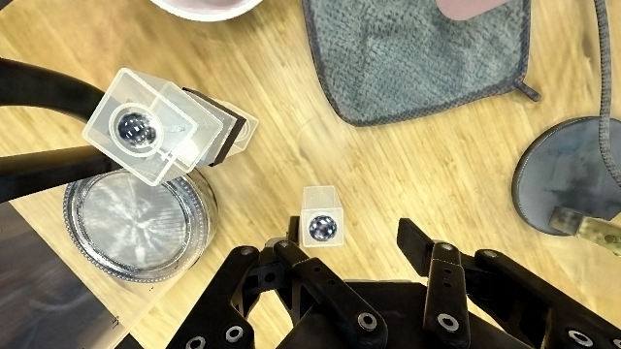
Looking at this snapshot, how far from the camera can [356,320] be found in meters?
0.07

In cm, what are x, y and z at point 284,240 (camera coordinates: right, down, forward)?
(-1.4, 3.5, 11.8)

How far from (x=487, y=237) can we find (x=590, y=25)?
25.6 cm

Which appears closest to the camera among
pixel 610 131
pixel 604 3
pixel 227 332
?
pixel 227 332

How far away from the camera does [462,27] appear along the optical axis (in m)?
0.23

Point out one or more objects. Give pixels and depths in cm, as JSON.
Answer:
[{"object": "clear grinder", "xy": [182, 120], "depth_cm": 11.0}, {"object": "lamp cord", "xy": [605, 80], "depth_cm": 22.5}]

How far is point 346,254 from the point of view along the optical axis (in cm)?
29.7

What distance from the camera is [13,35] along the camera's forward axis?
239mm

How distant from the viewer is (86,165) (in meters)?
0.16

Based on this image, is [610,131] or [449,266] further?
[610,131]

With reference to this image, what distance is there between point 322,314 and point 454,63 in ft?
0.90

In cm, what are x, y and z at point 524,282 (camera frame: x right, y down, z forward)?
(8.8, 4.5, 9.1)

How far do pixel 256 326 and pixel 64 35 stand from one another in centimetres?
42.4

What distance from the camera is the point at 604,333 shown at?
69 millimetres

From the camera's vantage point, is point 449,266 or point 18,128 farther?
point 18,128

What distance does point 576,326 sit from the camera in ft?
0.23

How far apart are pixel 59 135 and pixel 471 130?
1.595 ft

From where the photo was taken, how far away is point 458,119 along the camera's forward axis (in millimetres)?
258
